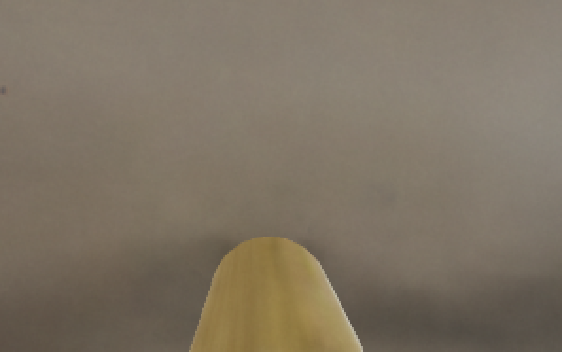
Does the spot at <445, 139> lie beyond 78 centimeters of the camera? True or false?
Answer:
False
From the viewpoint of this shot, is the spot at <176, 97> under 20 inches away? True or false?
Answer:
True
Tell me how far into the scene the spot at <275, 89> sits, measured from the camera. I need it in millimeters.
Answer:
The depth is 286 millimeters.
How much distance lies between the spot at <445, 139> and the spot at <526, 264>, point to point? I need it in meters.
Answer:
0.137 meters or so.
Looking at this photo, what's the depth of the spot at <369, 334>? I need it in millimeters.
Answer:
331 millimeters, roughly.
